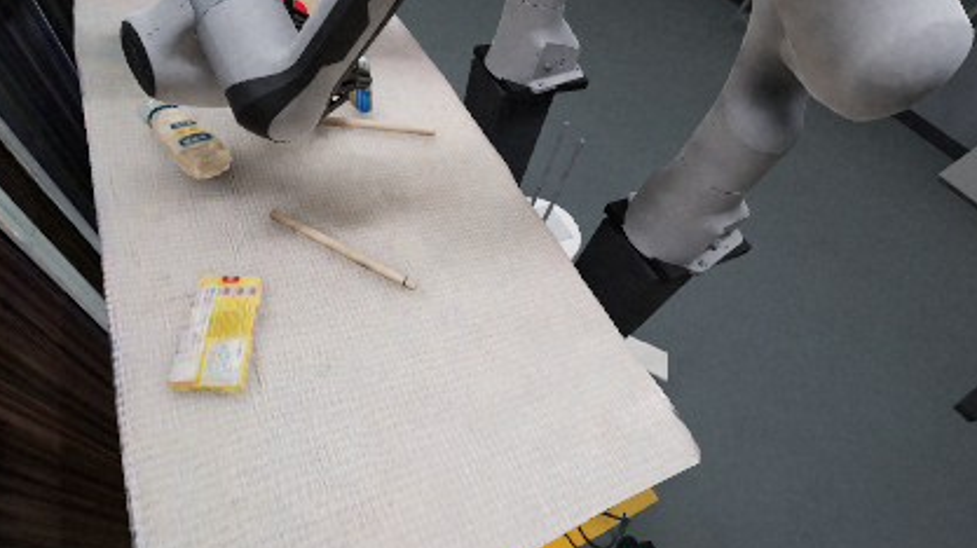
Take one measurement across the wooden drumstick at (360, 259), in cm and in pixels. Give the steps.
Real span ≈ 23.6 cm
Edge pixels: (269, 212), (416, 288)
Apparent span = √((416 − 269)² + (288 − 212)²) = 165 px
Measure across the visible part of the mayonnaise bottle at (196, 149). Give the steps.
Real span ≈ 12.5 cm
Edge pixels: (157, 110), (219, 172)
Apparent span = √((219 − 157)² + (172 − 110)²) = 88 px
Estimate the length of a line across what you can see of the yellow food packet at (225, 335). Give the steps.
Real span ≈ 7.8 cm
Edge pixels: (183, 328), (252, 341)
Apparent span = √((252 − 183)² + (341 − 328)²) = 70 px
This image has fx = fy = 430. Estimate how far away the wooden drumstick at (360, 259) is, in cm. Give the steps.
Depth = focal length × real span ÷ apparent span = 430 × 23.6 ÷ 165 = 61.5 cm
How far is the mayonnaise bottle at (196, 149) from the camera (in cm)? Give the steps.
Depth = focal length × real span ÷ apparent span = 430 × 12.5 ÷ 88 = 61.1 cm
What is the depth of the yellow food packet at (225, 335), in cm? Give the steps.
Depth = focal length × real span ÷ apparent span = 430 × 7.8 ÷ 70 = 47.9 cm
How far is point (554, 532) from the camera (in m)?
0.457
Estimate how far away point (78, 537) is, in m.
0.611
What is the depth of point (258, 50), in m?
0.407
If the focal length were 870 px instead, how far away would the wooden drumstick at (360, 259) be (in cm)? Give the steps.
Depth = focal length × real span ÷ apparent span = 870 × 23.6 ÷ 165 = 124.4 cm
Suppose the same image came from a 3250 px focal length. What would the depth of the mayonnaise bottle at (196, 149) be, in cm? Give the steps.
Depth = focal length × real span ÷ apparent span = 3250 × 12.5 ÷ 88 = 461.6 cm
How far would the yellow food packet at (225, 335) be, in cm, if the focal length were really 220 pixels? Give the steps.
Depth = focal length × real span ÷ apparent span = 220 × 7.8 ÷ 70 = 24.5 cm
